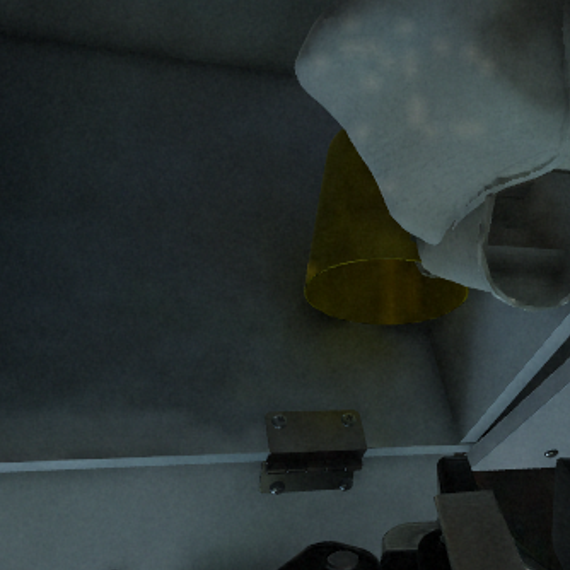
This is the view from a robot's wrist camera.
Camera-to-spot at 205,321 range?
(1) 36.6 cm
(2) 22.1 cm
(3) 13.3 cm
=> 1
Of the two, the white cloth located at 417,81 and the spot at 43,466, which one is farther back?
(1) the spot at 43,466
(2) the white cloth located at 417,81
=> 1
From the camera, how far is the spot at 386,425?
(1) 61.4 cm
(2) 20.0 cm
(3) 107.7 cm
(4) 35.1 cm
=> 4
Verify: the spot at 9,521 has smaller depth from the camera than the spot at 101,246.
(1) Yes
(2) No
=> 1
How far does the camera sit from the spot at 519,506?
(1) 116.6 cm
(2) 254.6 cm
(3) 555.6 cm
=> 1
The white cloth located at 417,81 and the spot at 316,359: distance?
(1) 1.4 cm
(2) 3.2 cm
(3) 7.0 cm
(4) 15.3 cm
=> 4
